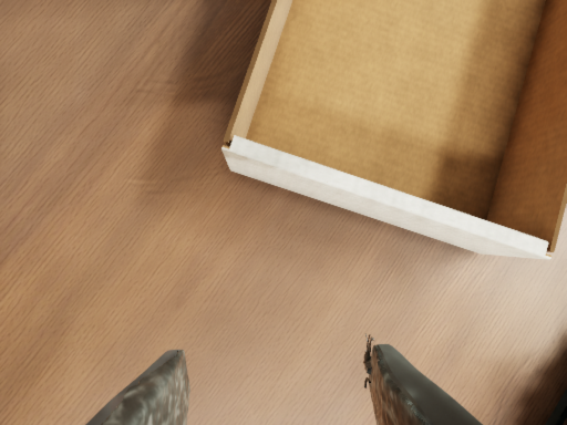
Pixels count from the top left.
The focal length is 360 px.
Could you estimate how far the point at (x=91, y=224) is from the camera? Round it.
Roughly 22 centimetres from the viewpoint.
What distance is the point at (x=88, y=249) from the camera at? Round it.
Estimated at 22 centimetres.
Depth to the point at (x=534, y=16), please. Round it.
The camera is 25 centimetres from the point at (x=534, y=16).
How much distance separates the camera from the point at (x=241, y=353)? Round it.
About 22 centimetres from the camera.
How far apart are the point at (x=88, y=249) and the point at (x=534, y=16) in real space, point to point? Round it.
Just about 34 centimetres.
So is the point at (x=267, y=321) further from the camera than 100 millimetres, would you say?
Yes
